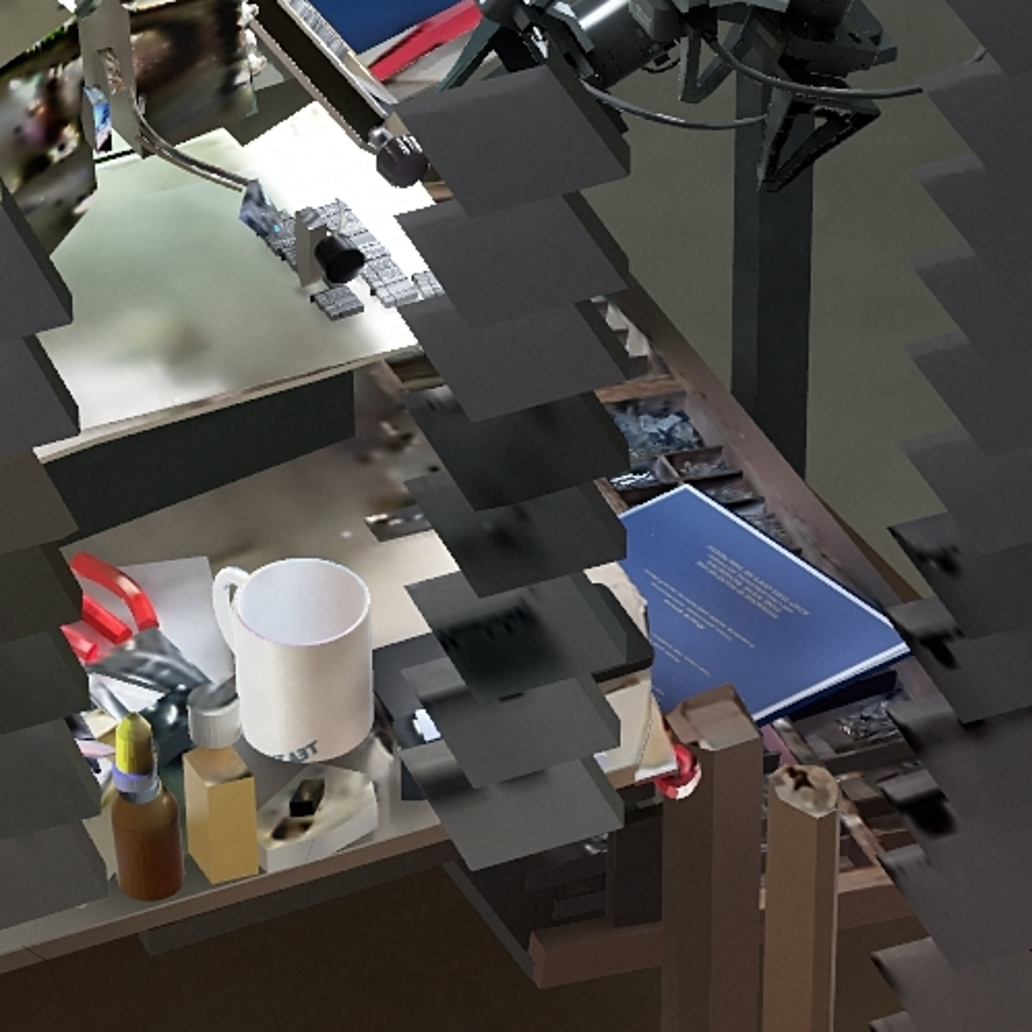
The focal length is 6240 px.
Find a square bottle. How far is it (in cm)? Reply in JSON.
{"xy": [234, 815], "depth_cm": 361.0}
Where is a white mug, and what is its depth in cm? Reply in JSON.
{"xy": [298, 697], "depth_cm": 368.1}
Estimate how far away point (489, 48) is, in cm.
392.4
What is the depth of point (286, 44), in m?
3.87
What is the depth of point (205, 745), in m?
3.60
